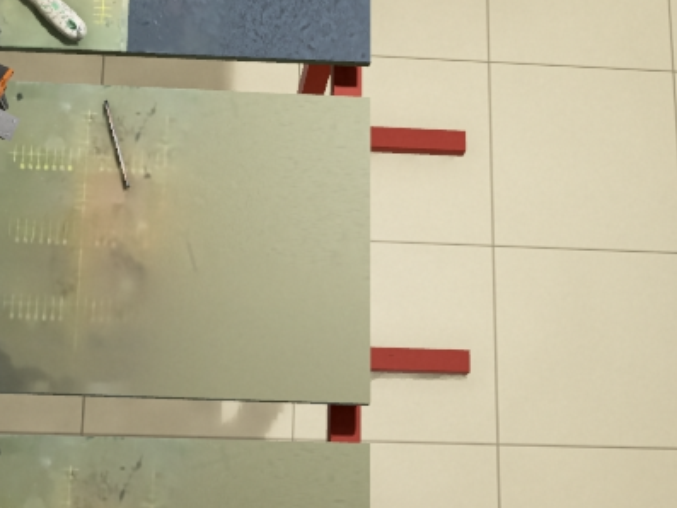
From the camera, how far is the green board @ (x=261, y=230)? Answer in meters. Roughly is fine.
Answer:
1.6 meters
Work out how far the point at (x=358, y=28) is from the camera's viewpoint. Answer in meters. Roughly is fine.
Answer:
1.7 meters
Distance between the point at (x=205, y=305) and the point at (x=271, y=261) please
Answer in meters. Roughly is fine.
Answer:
0.1 meters
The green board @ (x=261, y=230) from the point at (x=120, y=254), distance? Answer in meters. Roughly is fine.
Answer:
0.2 meters
